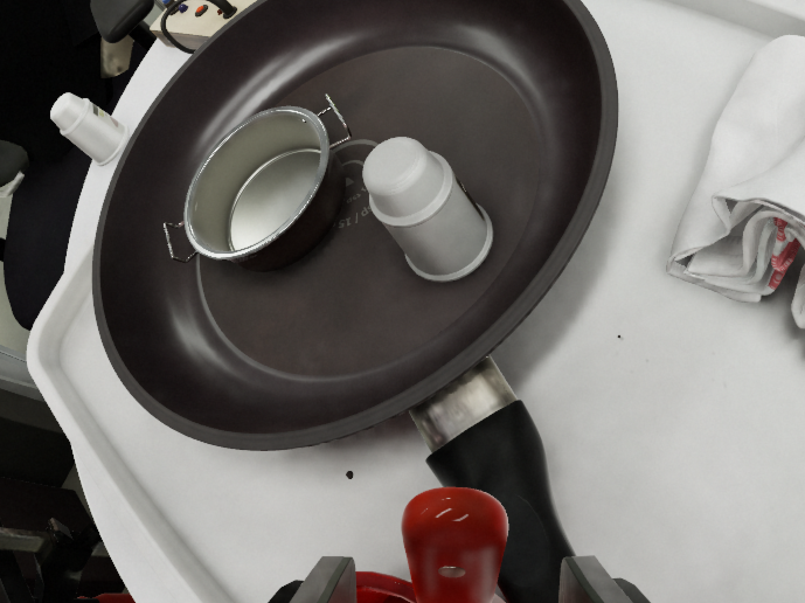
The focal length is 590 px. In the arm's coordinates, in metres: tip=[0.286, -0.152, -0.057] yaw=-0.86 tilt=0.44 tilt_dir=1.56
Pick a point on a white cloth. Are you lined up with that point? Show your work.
White cloth: pixel (793, 125)
Going straight down, the gripper lands at: (472, 589)
Gap right in the image ≈ 0.136 m
Gap up in the image ≈ 0.187 m
Image right, in the arm's axes = (cos(yaw), sin(yaw)) = (cos(-0.86), sin(-0.86)) = (0.652, -0.758)
Image up, in the arm's axes = (-sin(yaw), cos(yaw)) = (0.758, 0.652)
Move = gap right × image right + gap up × image up = 0.136 × (0.652, -0.758) + 0.187 × (0.758, 0.652) = (0.230, 0.019) m
Target = tip + move = (0.286, -0.152) + (0.230, 0.019) = (0.516, -0.133) m
Distance to move = √(0.230² + 0.019²) = 0.231 m
Lined up (within 0.02 m)? 0.231 ≥ 0.02, so no
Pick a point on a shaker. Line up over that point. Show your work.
Shaker: pixel (445, 234)
Going straight down, the gripper lands at: (472, 589)
Gap right in the image ≈ -0.032 m
Gap up in the image ≈ 0.139 m
Image right, in the arm's axes = (cos(yaw), sin(yaw)) = (cos(-0.86), sin(-0.86)) = (0.652, -0.758)
Image up, in the arm's axes = (-sin(yaw), cos(yaw)) = (0.758, 0.652)
Move = gap right × image right + gap up × image up = -0.032 × (0.652, -0.758) + 0.139 × (0.758, 0.652) = (0.084, 0.115) m
Target = tip + move = (0.286, -0.152) + (0.084, 0.115) = (0.370, -0.037) m
Distance to move = √(0.084² + 0.115²) = 0.142 m
Lined up to begin with (within 0.02 m)? 0.142 ≥ 0.02, so no
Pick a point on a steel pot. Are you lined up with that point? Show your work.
Steel pot: pixel (280, 184)
Going straight down, the gripper lands at: (472, 589)
Gap right in the image ≈ -0.152 m
Gap up in the image ≈ 0.216 m
Image right, in the arm's axes = (cos(yaw), sin(yaw)) = (cos(-0.86), sin(-0.86)) = (0.652, -0.758)
Image up, in the arm's axes = (-sin(yaw), cos(yaw)) = (0.758, 0.652)
Move = gap right × image right + gap up × image up = -0.152 × (0.652, -0.758) + 0.216 × (0.758, 0.652) = (0.065, 0.256) m
Target = tip + move = (0.286, -0.152) + (0.065, 0.256) = (0.351, 0.104) m
Distance to move = √(0.065² + 0.256²) = 0.264 m
Lined up (within 0.02 m)? 0.264 ≥ 0.02, so no
